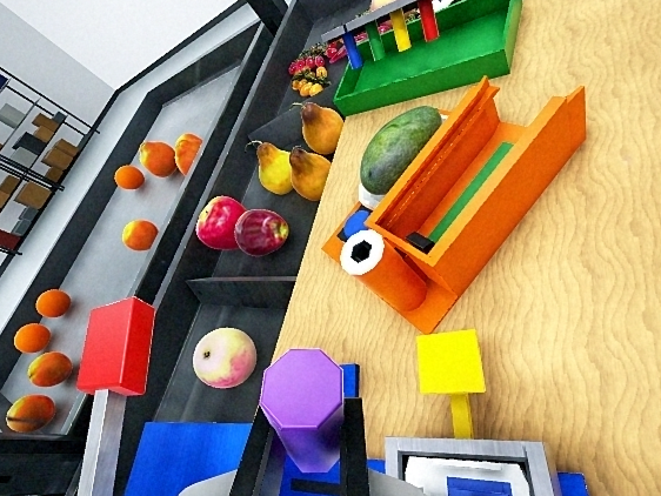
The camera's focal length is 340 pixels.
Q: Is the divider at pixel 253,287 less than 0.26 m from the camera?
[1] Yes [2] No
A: 2
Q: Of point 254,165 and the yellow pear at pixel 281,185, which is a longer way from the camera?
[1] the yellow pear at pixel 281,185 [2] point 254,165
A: 2
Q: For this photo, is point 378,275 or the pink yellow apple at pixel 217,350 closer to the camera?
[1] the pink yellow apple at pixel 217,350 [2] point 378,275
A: 2
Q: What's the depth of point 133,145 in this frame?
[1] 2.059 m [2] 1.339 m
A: 2
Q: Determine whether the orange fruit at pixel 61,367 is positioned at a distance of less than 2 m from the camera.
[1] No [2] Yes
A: 2
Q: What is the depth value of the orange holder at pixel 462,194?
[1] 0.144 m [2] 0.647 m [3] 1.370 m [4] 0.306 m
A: 4
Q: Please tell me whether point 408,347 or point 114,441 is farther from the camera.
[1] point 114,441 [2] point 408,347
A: 2
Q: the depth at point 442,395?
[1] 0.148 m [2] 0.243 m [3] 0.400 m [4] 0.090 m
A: 2
